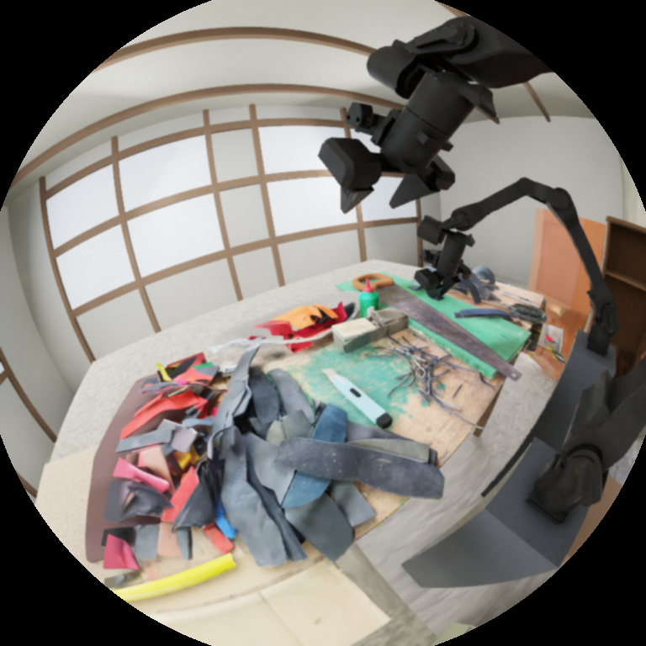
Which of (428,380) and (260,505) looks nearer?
(260,505)

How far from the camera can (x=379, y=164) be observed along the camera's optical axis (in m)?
0.18

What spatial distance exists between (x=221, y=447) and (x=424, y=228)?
61.8cm

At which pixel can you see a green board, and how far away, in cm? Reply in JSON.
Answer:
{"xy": [500, 340], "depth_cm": 40.8}

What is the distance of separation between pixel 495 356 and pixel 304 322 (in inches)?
16.50

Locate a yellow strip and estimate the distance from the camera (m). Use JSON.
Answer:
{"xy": [218, 566], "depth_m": 0.131}

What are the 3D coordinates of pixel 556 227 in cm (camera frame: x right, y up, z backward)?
(147.4, 60.3, -86.9)

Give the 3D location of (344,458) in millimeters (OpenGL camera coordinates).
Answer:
(25, -159, -246)

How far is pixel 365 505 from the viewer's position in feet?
0.65

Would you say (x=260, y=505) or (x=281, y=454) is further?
(x=281, y=454)

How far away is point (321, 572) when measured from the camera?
138mm

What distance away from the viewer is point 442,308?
58.2 centimetres

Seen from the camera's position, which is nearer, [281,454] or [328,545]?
[328,545]

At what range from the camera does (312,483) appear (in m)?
0.22

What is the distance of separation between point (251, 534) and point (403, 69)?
495mm

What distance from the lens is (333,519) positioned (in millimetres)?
184

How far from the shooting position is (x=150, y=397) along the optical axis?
1.199ft

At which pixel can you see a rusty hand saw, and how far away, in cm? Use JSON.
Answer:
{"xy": [383, 288], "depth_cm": 75.9}

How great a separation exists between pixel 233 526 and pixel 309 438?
147 mm

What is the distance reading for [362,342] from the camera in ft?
1.60

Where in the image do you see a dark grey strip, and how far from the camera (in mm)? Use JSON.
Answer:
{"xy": [339, 464], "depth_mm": 239}
